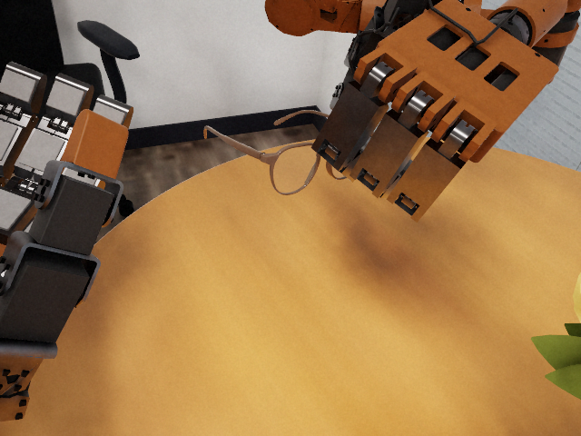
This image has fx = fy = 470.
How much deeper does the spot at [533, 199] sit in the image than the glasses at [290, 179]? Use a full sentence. The difference in camera distance, the spot at [533, 199] minus the glasses at [290, 179], is 27.2 cm.
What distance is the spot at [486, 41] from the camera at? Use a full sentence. From where the picture was taken, the spot at [486, 41] is about 39.7 cm away.
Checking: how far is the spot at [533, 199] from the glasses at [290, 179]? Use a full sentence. Measured in 3D, the distance from the spot at [533, 199] to the glasses at [290, 179] is 46.1 cm.
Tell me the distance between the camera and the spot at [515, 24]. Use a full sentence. In this image, the depth of the spot at [515, 24] is roughly 41.7 cm.
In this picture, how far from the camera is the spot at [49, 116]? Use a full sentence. The distance between the lens and the spot at [49, 116] is 41.7 cm.
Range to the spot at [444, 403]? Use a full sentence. Along the camera's viewing axis, the spot at [444, 403] is 46.5 cm out.
